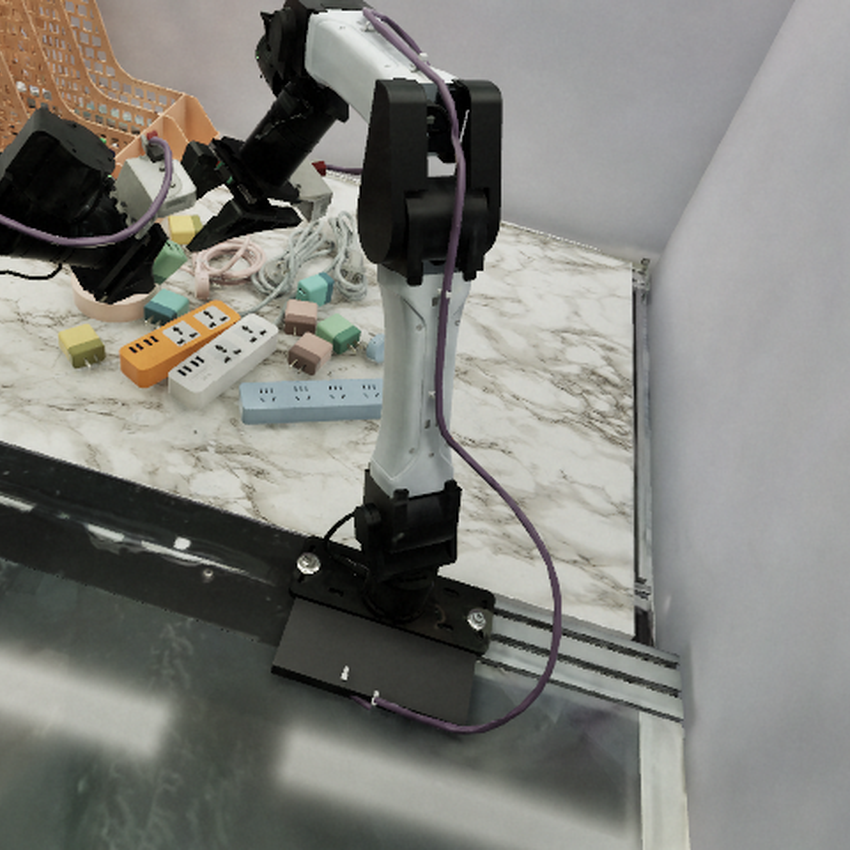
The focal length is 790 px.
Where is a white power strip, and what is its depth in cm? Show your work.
Position in the image: (236, 358)
Edge pixels: (209, 343), (238, 380)
Apparent size = sqrt((238 - 209)^2 + (380 - 343)^2) = 47 px
Actual size ≈ 5.7 cm
Distance = focal length * actual size / apparent size = 790 * 5.7 / 47 = 95.8 cm
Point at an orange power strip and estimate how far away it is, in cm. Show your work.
Position in the image: (183, 333)
Edge pixels: (122, 373), (238, 315)
Apparent size = sqrt((238 - 122)^2 + (373 - 315)^2) = 130 px
Actual size ≈ 16.4 cm
Distance = focal length * actual size / apparent size = 790 * 16.4 / 130 = 99.7 cm
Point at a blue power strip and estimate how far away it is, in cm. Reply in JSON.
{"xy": [259, 408], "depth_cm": 90.9}
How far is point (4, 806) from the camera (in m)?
0.62
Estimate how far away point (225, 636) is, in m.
0.74
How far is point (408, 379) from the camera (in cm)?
62.5
